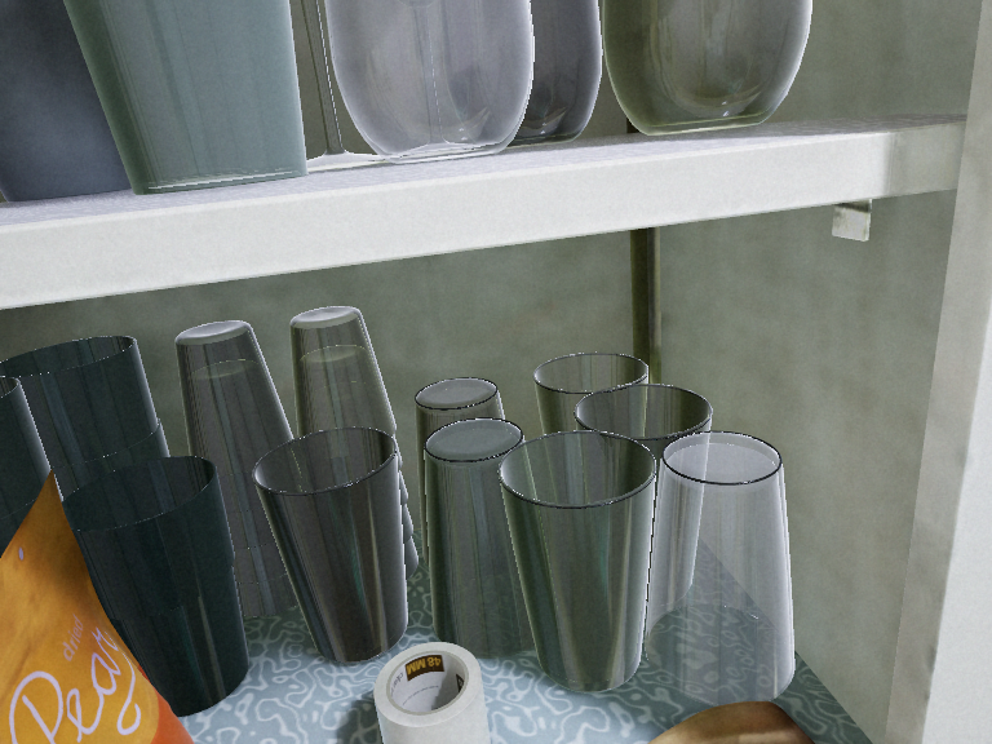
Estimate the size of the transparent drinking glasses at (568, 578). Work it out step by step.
Real size: about 15.0 cm
Endpoints: (560, 685), (580, 430)
Size in pixels = sqrt((580 - 560)^2 + (685 - 430)^2) = 256 px
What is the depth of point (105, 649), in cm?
30.6
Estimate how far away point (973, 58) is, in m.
0.228
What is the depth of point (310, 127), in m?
0.460
